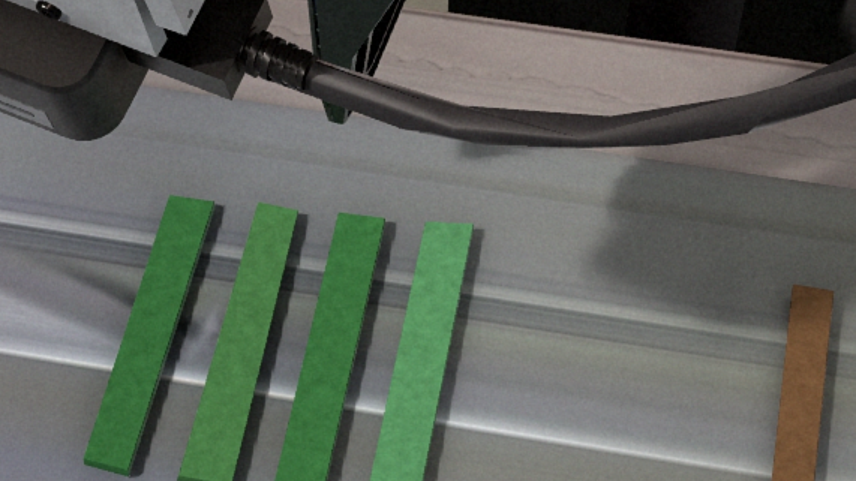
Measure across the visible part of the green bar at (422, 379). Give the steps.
True size: about 1.1 cm
Edge pixels: (393, 373), (441, 383)
Size in the image = sqrt((441 - 393)^2 + (383 - 373)^2) = 49 px
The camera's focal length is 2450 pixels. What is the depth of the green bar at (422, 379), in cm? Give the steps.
Depth = focal length * true size / size in the image = 2450 * 1.1 / 49 = 55.0 cm
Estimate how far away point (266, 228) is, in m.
0.577
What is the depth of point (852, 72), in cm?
37.0
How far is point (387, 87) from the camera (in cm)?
38.9
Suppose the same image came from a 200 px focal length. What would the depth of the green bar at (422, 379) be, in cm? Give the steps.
Depth = focal length * true size / size in the image = 200 * 1.1 / 49 = 4.5 cm
